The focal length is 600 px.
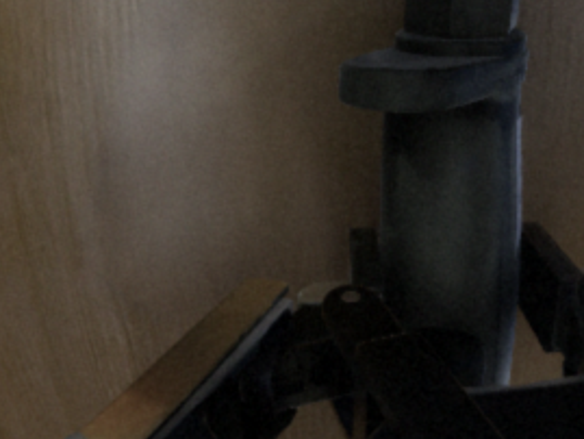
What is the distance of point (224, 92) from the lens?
0.550 feet

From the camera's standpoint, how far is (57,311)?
206 millimetres

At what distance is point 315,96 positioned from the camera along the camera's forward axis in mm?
167

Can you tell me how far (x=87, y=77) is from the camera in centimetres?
16.8

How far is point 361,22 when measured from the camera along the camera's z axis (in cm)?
15.7

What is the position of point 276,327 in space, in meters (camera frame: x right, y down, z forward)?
(-0.003, 0.020, 0.113)

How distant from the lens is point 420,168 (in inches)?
5.04

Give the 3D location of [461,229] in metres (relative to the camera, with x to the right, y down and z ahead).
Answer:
(0.037, 0.003, 0.130)

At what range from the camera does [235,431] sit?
0.340 ft

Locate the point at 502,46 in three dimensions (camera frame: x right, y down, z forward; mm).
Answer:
(44, -35, 116)

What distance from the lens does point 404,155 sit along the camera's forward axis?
0.129 m

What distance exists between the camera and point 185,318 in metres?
0.202
